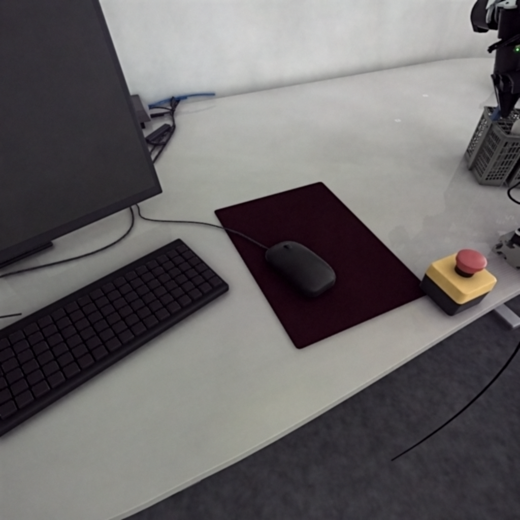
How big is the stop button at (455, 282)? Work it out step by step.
Real size: about 8.9 cm
Opposite edges: (429, 296), (484, 268)
Size in pixels = sqrt((484 - 429)^2 + (296 - 268)^2) = 62 px
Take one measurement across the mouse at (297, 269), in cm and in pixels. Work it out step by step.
Real size: about 6.2 cm
Opposite edges: (288, 280), (313, 252)
Size in pixels = sqrt((313 - 288)^2 + (280 - 252)^2) = 38 px
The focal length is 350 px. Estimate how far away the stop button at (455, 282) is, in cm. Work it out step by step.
Depth = focal length * real size / size in pixels = 350 * 8.9 / 62 = 50.2 cm
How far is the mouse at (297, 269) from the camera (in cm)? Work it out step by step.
Depth = focal length * real size / size in pixels = 350 * 6.2 / 38 = 57.1 cm
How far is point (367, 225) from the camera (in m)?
0.694
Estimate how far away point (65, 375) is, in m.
0.454
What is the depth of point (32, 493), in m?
0.379
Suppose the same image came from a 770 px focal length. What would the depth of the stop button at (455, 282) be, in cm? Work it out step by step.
Depth = focal length * real size / size in pixels = 770 * 8.9 / 62 = 110.5 cm
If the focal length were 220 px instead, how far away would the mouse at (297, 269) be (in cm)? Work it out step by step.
Depth = focal length * real size / size in pixels = 220 * 6.2 / 38 = 35.9 cm
